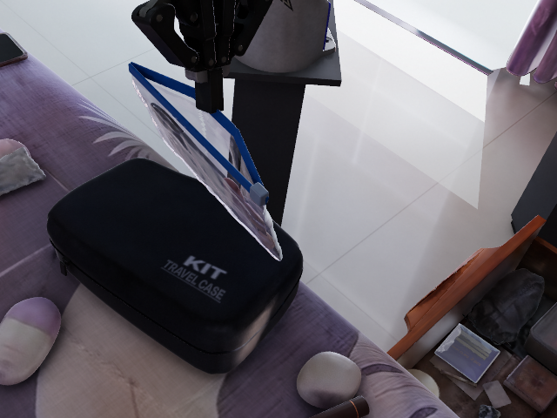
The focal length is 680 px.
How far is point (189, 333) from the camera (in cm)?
64.6
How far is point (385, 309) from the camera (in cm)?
128.5
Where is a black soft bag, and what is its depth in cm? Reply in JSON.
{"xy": [496, 323], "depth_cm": 108.2}
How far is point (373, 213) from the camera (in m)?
1.45
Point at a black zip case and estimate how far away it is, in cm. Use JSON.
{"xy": [193, 302], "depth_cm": 65.4}
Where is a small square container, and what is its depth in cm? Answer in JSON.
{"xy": [540, 382], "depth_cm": 104.3}
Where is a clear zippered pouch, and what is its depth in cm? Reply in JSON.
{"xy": [167, 105], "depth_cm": 58.5}
